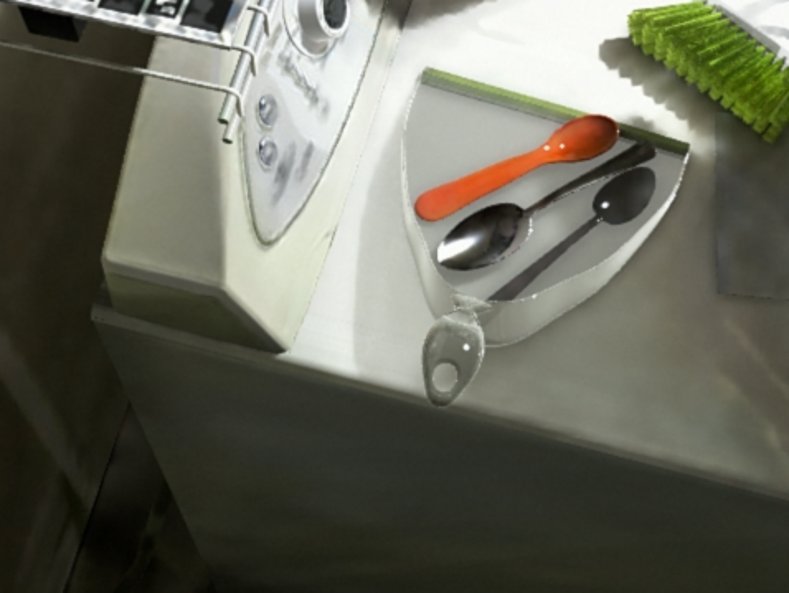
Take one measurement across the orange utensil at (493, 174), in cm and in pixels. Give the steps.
Real size ≈ 16.4 cm
Edges: (414, 207), (617, 125)
Size in the image = sqrt((617 - 414)^2 + (207 - 125)^2) = 219 px
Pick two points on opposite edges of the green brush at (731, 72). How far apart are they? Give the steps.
Real size ≈ 6.4 cm
Edges: (715, 100), (758, 28)
Size in the image = sqrt((758 - 715)^2 + (100 - 28)^2) = 84 px
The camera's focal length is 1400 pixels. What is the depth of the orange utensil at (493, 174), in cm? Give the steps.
Distance from the camera = focal length * real size / size in the image = 1400 * 16.4 / 219 = 104.8 cm
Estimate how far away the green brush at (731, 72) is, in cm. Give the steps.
Distance from the camera = focal length * real size / size in the image = 1400 * 6.4 / 84 = 106.7 cm
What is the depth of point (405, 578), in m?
1.404
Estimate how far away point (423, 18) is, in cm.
109.4
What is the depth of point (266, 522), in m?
1.352
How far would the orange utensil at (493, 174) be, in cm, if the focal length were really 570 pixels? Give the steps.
Distance from the camera = focal length * real size / size in the image = 570 * 16.4 / 219 = 42.7 cm
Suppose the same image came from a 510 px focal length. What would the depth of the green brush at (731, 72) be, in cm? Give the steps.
Distance from the camera = focal length * real size / size in the image = 510 * 6.4 / 84 = 38.9 cm
